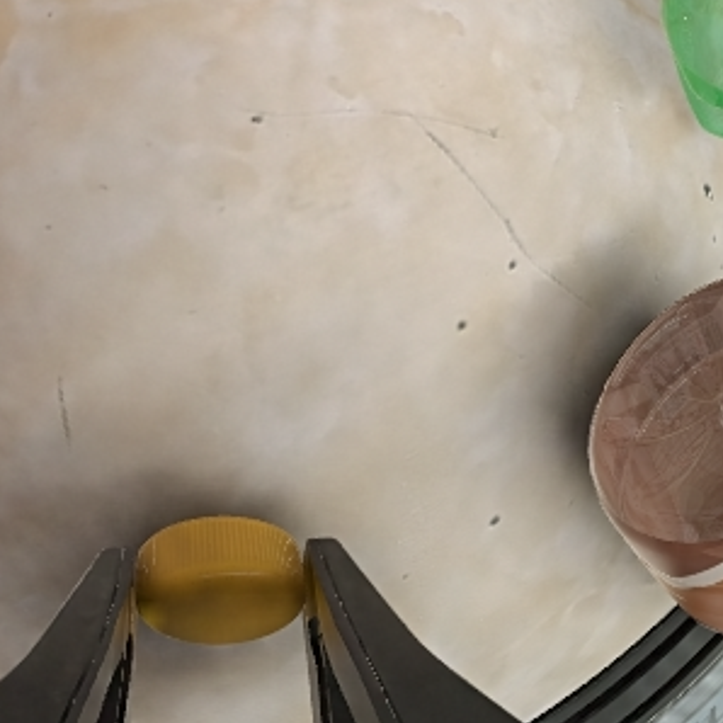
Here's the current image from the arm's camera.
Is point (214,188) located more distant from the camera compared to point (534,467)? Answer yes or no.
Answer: no
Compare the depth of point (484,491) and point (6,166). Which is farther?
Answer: point (484,491)
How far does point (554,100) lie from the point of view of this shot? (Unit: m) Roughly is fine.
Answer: 0.11 meters
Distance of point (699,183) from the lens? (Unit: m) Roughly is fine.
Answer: 0.13 meters
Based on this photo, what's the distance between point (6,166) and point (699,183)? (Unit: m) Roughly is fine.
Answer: 0.18 meters
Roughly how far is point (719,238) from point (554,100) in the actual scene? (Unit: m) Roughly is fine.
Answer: 0.07 meters
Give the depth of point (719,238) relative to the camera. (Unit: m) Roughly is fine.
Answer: 0.14 meters
